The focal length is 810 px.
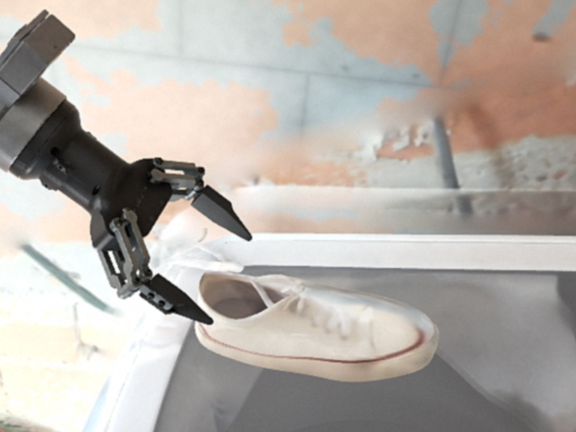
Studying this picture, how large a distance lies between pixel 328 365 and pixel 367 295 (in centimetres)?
6.6

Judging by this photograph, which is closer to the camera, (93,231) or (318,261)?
(93,231)

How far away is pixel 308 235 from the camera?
0.802 metres

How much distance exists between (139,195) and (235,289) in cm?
13.4

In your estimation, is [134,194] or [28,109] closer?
[28,109]

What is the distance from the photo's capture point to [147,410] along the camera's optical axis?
25.66 inches

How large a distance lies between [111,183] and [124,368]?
18.6 cm

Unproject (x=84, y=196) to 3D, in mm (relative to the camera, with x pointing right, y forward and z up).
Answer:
(-155, 620, 15)

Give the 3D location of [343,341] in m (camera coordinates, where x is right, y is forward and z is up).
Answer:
(0.044, 0.646, -0.099)

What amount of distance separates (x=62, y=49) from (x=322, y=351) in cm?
30.2

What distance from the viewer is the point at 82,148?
0.615 m

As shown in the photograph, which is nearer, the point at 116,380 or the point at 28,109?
the point at 28,109

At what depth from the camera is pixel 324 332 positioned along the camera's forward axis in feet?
2.127

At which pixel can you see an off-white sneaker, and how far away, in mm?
[342,348], 647 mm

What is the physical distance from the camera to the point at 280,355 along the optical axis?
0.666 metres

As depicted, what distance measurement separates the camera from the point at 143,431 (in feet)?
2.086

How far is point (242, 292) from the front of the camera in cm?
72.3

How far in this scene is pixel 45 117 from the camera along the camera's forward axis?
1.948 ft
